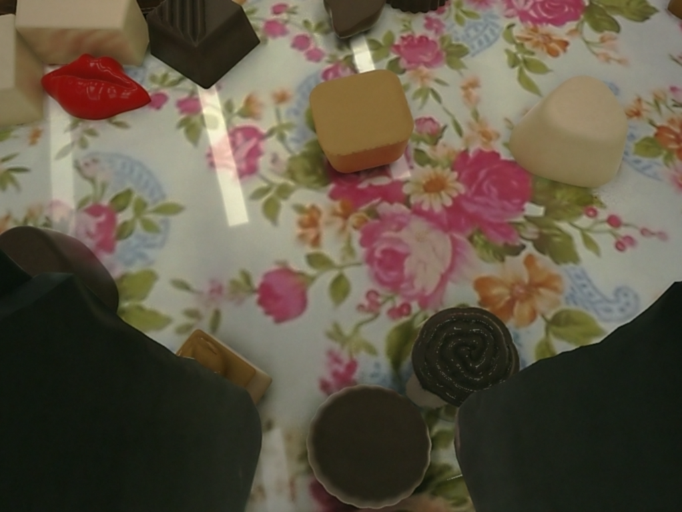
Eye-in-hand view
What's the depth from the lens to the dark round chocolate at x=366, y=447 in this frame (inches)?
4.3in.
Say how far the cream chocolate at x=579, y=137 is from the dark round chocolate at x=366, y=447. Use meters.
0.102m.
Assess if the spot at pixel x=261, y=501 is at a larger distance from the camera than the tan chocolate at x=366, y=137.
No.
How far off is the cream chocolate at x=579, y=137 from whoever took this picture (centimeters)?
14.2cm.
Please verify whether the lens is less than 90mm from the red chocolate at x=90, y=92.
No.
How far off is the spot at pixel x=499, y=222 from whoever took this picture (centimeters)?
15.0cm.
